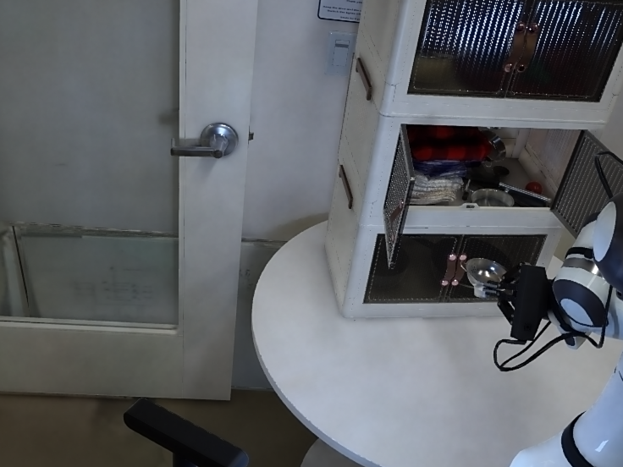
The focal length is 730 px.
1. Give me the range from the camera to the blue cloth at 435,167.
I'd say 1.56 m.
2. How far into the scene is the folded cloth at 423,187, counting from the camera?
Its depth is about 1.57 m.
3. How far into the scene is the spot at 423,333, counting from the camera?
Roughly 1.68 m from the viewpoint.
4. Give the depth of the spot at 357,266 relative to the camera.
Roughly 1.60 m.
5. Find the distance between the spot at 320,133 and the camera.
It's roughly 1.93 m from the lens.
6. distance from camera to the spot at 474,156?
Depth: 1.57 m.
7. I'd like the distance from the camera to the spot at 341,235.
Somewhere near 1.70 m.
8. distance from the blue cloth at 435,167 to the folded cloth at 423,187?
I'd say 0.05 m.
